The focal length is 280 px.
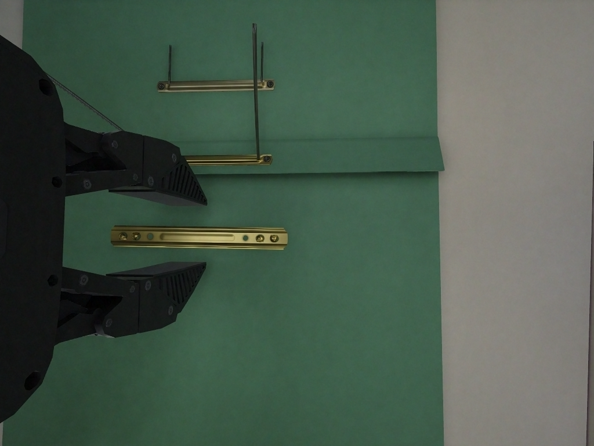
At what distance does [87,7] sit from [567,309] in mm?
459

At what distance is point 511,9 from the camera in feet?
0.725

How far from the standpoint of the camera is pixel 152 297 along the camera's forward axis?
136 mm

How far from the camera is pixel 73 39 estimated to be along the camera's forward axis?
24.1 cm

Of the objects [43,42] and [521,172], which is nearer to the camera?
[521,172]

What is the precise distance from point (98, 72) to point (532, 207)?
14.55 inches

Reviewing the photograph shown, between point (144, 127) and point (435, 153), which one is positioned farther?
point (144, 127)

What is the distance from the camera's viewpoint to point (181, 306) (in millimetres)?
165

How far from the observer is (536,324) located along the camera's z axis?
20.9 cm

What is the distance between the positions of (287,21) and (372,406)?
31.3cm

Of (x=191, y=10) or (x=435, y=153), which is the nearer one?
(x=435, y=153)

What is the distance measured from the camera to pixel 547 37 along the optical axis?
218 millimetres

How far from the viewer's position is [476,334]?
0.211m

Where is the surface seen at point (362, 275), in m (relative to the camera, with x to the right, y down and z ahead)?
(0.051, 0.041, 0.217)

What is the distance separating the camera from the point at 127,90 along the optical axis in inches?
9.31

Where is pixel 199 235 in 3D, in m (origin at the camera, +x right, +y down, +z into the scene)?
(-0.079, 0.010, 0.226)

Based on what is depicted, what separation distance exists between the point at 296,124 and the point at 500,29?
0.582ft
